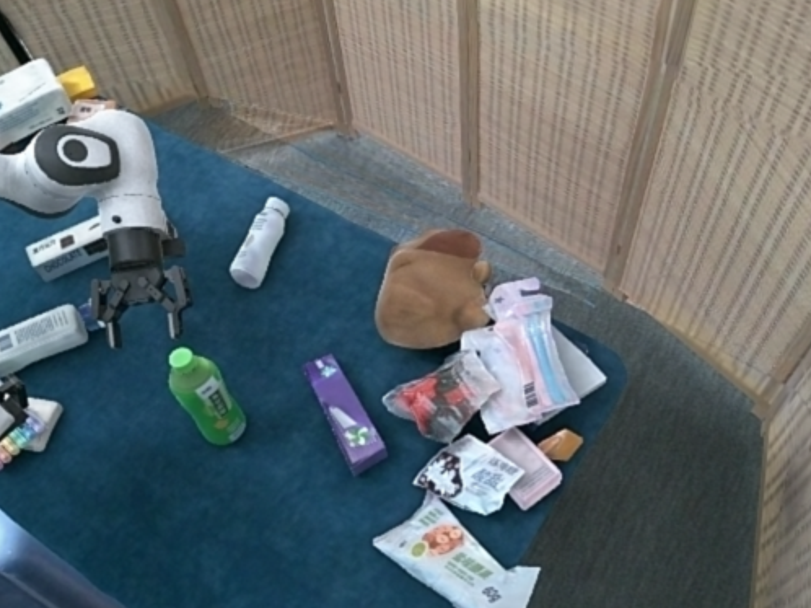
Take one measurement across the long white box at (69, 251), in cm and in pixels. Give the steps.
Actual span ≈ 6.8 cm
Opposite edges: (61, 231), (77, 268)
Span in pixels = √((77 - 61)² + (268 - 231)²) = 40 px
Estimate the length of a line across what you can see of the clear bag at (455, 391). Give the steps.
Actual span ≈ 12.2 cm
Opposite edges: (415, 420), (486, 370)
Span in pixels = √((486 - 415)² + (420 - 370)²) = 87 px
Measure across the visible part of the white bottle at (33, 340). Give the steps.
Actual span ≈ 6.5 cm
Opposite edges: (25, 321), (40, 358)
Span in pixels = √((40 - 25)² + (358 - 321)²) = 40 px
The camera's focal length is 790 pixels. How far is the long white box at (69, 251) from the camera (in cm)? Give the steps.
Distance from the camera = focal length × actual span / span in pixels = 790 × 6.8 / 40 = 134.3 cm
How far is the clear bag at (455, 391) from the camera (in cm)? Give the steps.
Distance from the camera = focal length × actual span / span in pixels = 790 × 12.2 / 87 = 110.8 cm
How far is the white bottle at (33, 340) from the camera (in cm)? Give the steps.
Distance from the camera = focal length × actual span / span in pixels = 790 × 6.5 / 40 = 128.4 cm
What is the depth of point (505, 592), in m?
1.034
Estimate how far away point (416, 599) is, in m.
1.052
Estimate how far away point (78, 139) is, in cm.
106.8
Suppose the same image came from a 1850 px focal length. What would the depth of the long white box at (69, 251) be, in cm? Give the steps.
Distance from the camera = focal length × actual span / span in pixels = 1850 × 6.8 / 40 = 314.5 cm
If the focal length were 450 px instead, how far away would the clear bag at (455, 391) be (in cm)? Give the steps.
Distance from the camera = focal length × actual span / span in pixels = 450 × 12.2 / 87 = 63.1 cm
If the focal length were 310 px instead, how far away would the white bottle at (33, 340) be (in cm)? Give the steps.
Distance from the camera = focal length × actual span / span in pixels = 310 × 6.5 / 40 = 50.4 cm
